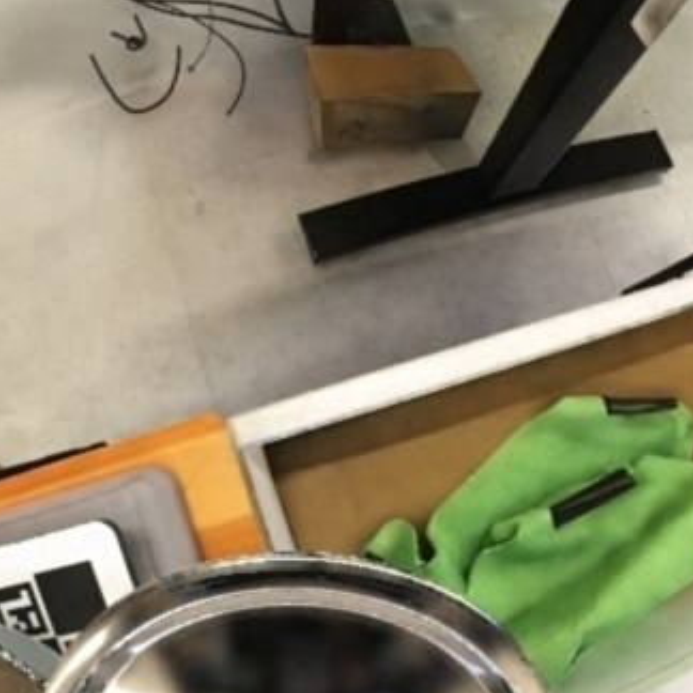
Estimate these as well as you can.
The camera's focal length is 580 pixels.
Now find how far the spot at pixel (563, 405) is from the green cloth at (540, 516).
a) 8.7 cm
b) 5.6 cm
b) 5.6 cm
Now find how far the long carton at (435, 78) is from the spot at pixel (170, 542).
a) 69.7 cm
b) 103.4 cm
a) 69.7 cm
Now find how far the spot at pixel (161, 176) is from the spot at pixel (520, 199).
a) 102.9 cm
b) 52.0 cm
b) 52.0 cm
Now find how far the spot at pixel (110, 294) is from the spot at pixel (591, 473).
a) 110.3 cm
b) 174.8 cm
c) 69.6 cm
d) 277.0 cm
c) 69.6 cm
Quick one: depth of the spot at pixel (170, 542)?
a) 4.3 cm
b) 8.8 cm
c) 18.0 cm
c) 18.0 cm
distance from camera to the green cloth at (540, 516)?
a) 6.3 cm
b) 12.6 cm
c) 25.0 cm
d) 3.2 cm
c) 25.0 cm
